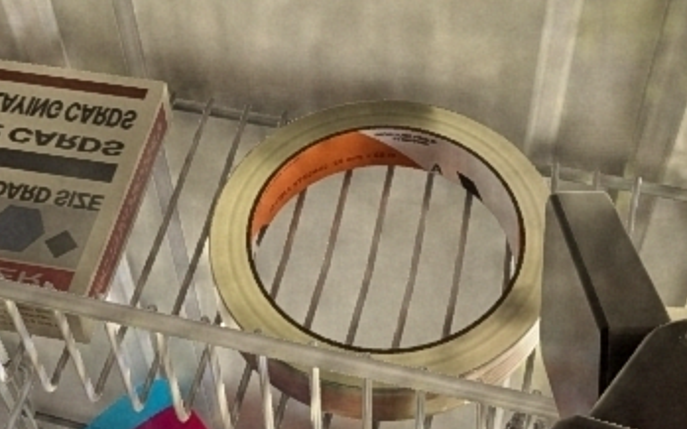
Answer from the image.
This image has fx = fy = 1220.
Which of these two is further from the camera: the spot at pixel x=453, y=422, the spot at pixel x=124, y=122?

the spot at pixel x=453, y=422

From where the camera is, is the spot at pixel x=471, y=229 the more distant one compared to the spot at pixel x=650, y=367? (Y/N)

Y

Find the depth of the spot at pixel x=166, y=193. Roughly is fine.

48 centimetres.

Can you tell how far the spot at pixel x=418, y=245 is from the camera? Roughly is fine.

Approximately 37 centimetres.

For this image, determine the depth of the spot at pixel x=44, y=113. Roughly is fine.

Depth: 38 centimetres.

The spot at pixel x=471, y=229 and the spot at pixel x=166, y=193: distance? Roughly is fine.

It comes to 12 centimetres.

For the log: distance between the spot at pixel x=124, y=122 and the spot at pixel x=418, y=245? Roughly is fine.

Roughly 10 centimetres in a straight line.

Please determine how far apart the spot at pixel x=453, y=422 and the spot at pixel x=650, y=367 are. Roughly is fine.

It's about 49 centimetres.

